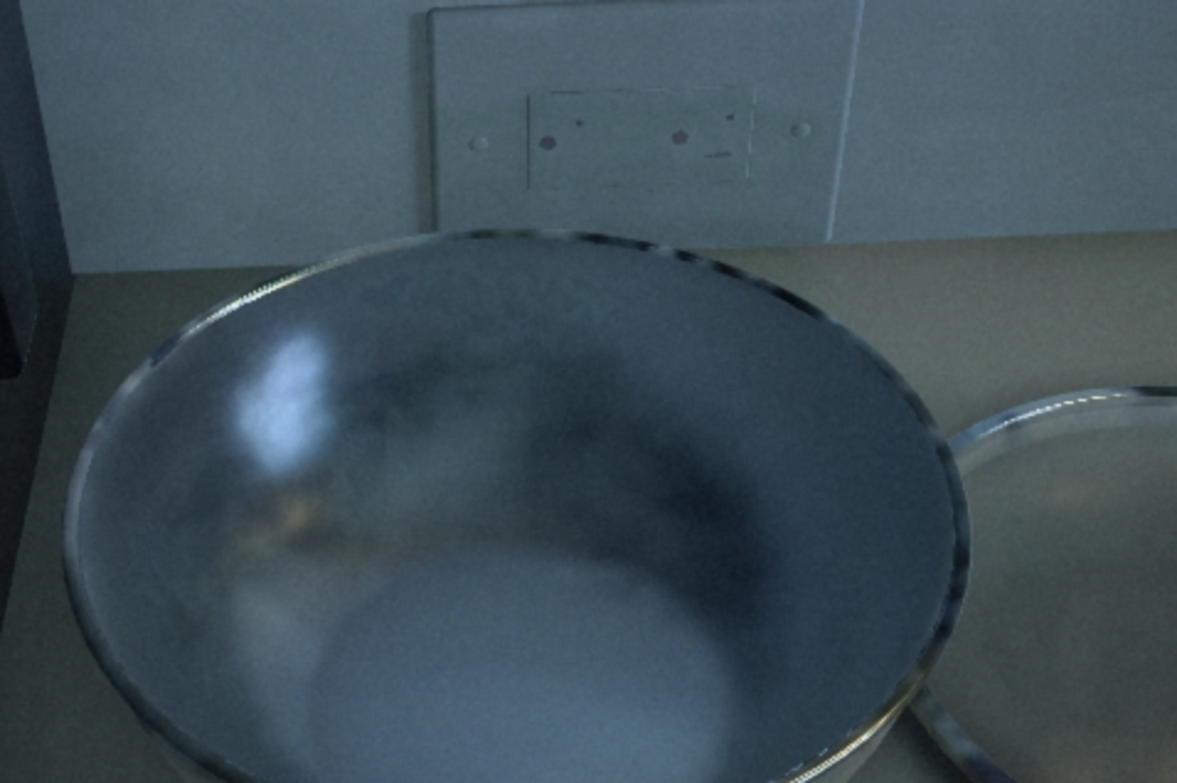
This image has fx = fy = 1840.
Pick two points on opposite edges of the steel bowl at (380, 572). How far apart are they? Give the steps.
Real size ≈ 19.5 cm
Edges: (62, 557), (972, 557)
Size in the image = 972 - 62 = 910 px
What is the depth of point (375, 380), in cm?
48.4
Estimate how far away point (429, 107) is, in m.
0.54
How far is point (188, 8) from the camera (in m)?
0.52
